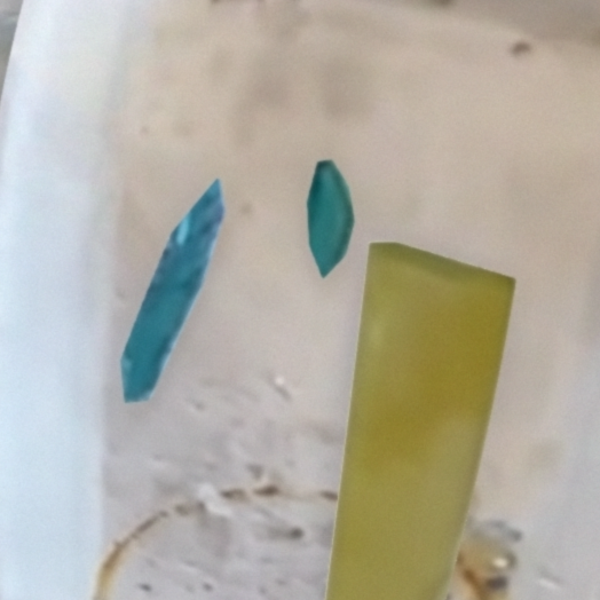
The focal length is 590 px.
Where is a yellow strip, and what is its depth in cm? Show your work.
Pixel: (384, 488)
Edge pixels: (344, 440), (482, 457)
Size in the image = √((482 - 344)² + (457 - 440)²) = 139 px
Real size ≈ 2.9 cm
Depth = focal length · real size / size in the image = 590 · 2.9 / 139 = 12.3 cm
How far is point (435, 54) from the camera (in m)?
0.11
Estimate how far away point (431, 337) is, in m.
0.11
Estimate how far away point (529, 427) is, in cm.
12.1
